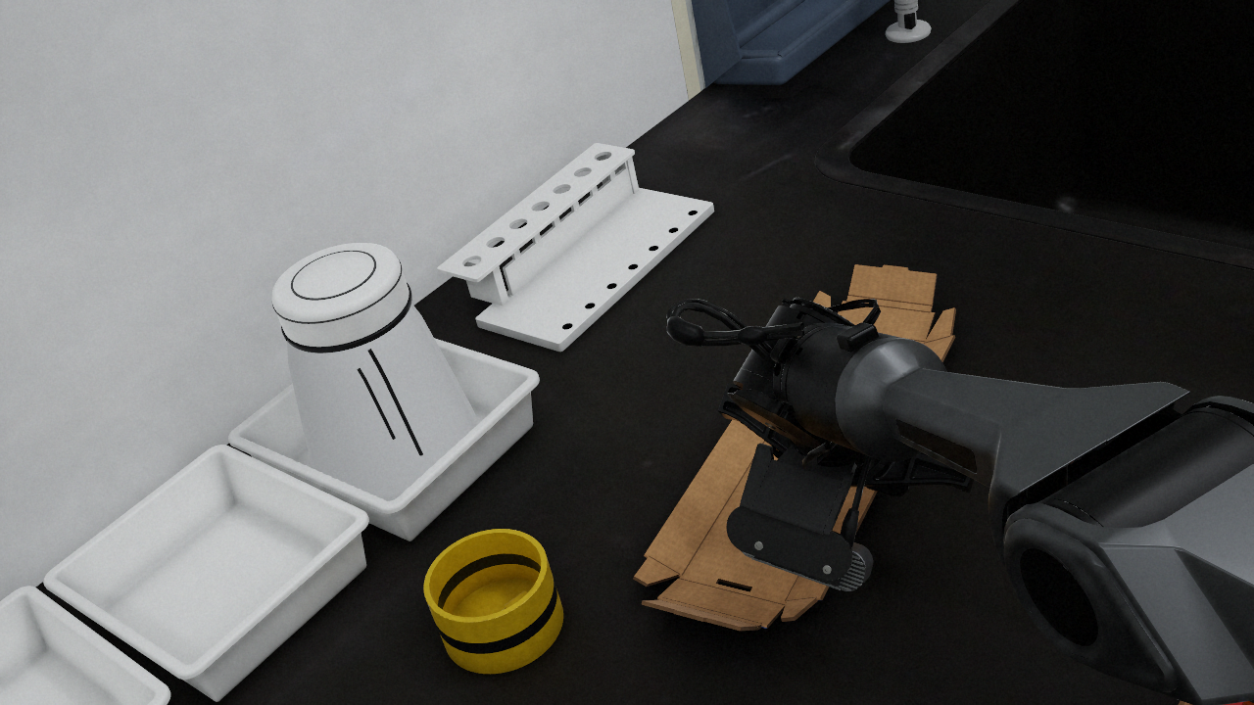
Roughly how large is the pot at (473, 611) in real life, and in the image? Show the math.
True span ≈ 9.5 cm
Edge pixels: (471, 534), (516, 668)
Span in the image = sqrt((516 - 471)^2 + (668 - 534)^2) = 141 px
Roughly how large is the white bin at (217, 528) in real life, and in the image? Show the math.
True span ≈ 16.5 cm
Edge pixels: (126, 643), (304, 481)
Span in the image = sqrt((304 - 126)^2 + (643 - 481)^2) = 241 px
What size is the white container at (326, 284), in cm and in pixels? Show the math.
True span ≈ 9.3 cm
Edge pixels: (279, 320), (403, 275)
Span in the image = sqrt((403 - 279)^2 + (320 - 275)^2) = 132 px
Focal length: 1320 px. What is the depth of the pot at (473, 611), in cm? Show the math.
Distance from the camera = focal length * true span / span in the image = 1320 * 9.5 / 141 = 88.9 cm
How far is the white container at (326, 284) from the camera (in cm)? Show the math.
Distance from the camera = focal length * true span / span in the image = 1320 * 9.3 / 132 = 93.0 cm
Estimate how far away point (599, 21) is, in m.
1.32
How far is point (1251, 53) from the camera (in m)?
1.47
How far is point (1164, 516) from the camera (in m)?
0.43
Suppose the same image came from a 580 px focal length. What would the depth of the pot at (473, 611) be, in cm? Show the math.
Distance from the camera = focal length * true span / span in the image = 580 * 9.5 / 141 = 39.1 cm
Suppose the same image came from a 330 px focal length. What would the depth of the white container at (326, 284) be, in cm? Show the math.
Distance from the camera = focal length * true span / span in the image = 330 * 9.3 / 132 = 23.3 cm
